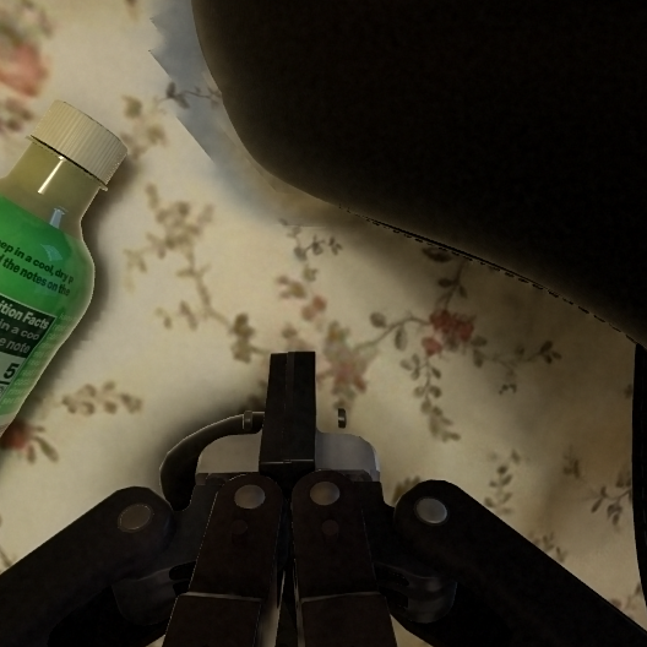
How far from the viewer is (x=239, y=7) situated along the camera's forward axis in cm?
15.0

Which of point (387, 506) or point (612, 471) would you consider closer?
point (387, 506)

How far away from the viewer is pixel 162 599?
9.5 cm

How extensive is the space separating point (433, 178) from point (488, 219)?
0.046ft

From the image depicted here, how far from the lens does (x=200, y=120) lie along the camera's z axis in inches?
10.07

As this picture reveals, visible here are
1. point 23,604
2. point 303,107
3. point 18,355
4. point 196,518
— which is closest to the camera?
point 23,604

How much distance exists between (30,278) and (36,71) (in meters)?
0.103

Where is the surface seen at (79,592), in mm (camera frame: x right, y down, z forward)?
(-36, 40, 83)

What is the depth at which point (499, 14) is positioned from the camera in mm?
82

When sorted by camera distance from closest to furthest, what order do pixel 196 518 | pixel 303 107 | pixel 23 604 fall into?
pixel 23 604, pixel 196 518, pixel 303 107

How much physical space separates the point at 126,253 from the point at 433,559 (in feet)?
0.627

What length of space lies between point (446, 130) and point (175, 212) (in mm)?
165

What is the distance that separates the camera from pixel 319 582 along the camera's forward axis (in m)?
0.084

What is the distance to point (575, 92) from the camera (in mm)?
76

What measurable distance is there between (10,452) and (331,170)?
0.185 meters

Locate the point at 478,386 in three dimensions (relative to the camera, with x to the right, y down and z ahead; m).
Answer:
(0.076, 0.031, 0.276)

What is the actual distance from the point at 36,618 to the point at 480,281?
23.8 cm

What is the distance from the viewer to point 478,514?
3.65 inches

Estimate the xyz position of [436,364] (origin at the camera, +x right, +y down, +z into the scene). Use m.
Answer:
(0.054, 0.020, 0.270)

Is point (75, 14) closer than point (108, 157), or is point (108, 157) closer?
point (108, 157)

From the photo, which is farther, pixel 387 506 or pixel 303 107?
pixel 303 107

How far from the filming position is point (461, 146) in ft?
0.331

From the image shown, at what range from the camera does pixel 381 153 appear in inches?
4.78
